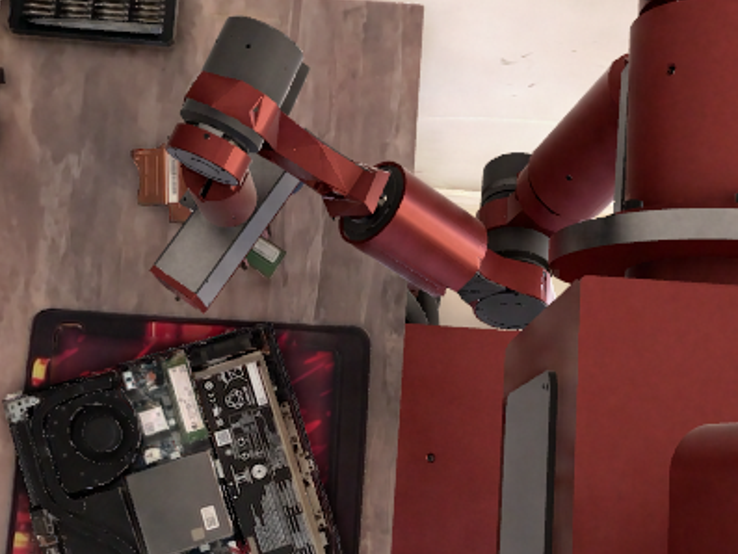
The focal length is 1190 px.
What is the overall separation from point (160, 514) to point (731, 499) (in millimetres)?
768

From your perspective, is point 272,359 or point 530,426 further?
point 272,359

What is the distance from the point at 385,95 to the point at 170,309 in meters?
0.295

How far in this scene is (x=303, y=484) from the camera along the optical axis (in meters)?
1.091

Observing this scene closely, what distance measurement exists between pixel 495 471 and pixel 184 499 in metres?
0.563

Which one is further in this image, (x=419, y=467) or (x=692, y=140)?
(x=419, y=467)

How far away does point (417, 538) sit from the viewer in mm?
1510

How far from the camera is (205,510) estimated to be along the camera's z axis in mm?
1069

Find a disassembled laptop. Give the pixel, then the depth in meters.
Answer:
[255,443], 1.083 meters

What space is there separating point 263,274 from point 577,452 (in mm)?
606

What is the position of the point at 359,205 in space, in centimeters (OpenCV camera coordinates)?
(-0.7, -5.2, 87.0)

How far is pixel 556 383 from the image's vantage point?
23.34 inches

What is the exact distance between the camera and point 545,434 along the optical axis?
595 millimetres

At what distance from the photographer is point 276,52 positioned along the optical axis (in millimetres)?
805

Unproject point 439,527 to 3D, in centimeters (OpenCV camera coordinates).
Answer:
(9.0, 31.7, 151.3)

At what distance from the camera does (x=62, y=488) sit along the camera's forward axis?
1.081 metres

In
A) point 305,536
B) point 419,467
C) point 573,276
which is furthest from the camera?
point 419,467

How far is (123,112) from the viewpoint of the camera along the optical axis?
1.163 metres
